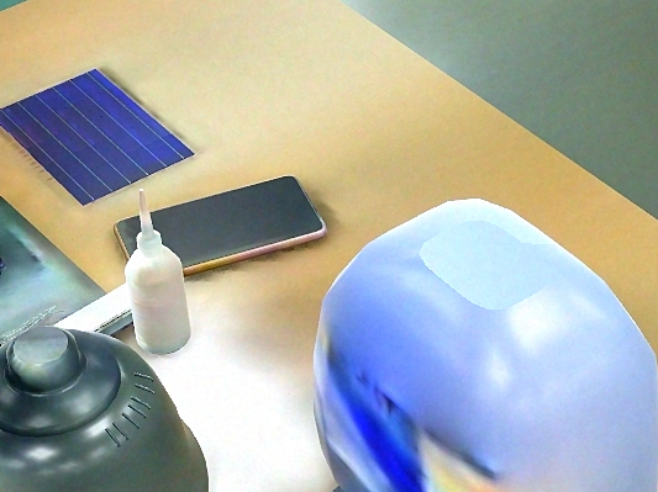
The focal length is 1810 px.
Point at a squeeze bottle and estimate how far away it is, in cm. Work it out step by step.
Pixel: (161, 301)
Opposite edges: (131, 304), (186, 296)
Apparent size = sqrt((186 - 131)**2 + (304 - 296)**2) = 56 px
Real size ~ 4.2 cm
Distance = focal length * real size / apparent size = 1810 * 4.2 / 56 = 135.8 cm
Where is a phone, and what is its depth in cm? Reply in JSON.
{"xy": [193, 232], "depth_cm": 148.4}
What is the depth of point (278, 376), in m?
1.366
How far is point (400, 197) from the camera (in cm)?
152.5
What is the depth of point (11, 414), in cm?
115.8
